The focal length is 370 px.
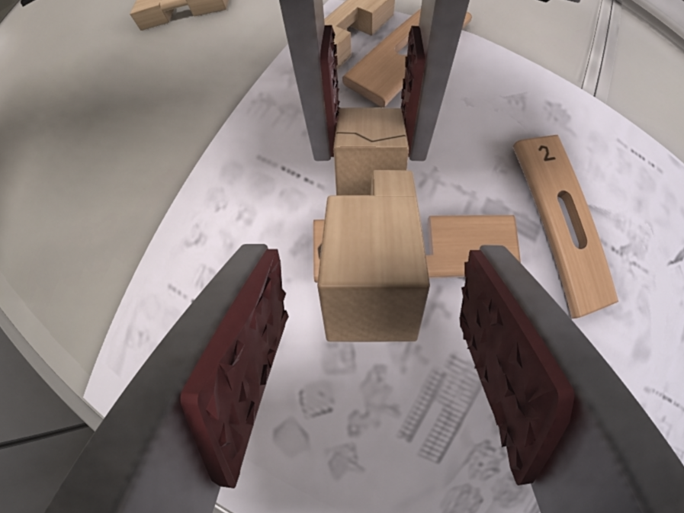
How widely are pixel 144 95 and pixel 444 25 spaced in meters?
0.206

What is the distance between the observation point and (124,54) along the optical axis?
8.39 inches

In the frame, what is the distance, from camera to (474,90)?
185 mm

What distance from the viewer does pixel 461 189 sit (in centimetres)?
17.2

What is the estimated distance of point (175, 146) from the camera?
0.191m

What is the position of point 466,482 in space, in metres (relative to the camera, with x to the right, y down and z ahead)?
(0.056, 0.104, 0.143)

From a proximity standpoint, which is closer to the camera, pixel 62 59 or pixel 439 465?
pixel 439 465

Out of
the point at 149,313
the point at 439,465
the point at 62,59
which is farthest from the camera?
the point at 62,59

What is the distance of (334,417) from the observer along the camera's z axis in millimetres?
154

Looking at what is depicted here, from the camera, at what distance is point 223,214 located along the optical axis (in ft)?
0.581

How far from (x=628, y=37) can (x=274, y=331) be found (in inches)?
12.84

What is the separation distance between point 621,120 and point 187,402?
0.258m

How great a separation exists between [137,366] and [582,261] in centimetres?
22.4

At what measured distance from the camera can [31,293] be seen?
0.179 meters

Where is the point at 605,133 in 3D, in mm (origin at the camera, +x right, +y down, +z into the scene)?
(155, -76, 176)

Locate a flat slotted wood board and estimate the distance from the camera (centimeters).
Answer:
(540, 161), 16.4 centimeters

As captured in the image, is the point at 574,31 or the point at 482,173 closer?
the point at 482,173

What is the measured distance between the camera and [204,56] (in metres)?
0.204
